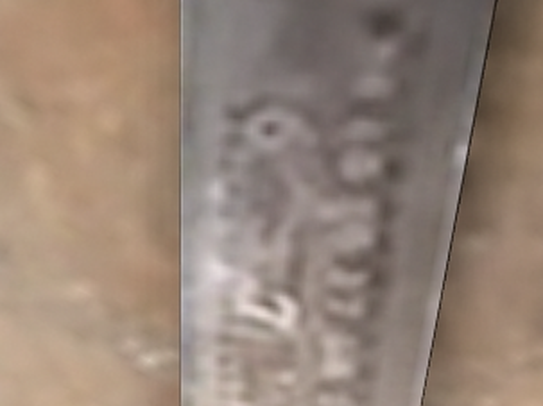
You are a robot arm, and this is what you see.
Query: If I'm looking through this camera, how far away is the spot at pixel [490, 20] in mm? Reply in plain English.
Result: Close to 89 mm.
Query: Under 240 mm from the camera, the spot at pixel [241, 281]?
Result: Yep.
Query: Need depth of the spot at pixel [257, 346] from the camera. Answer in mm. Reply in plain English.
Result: Looks like 109 mm.
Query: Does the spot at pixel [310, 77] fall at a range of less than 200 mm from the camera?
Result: Yep.
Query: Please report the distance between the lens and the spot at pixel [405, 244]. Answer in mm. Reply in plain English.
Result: The camera is 101 mm from the spot at pixel [405, 244].
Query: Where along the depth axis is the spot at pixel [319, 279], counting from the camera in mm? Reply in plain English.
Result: Estimated at 104 mm.
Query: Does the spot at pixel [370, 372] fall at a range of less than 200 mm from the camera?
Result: Yep.
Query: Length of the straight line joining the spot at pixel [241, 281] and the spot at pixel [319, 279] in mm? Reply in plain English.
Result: Straight line: 10 mm.
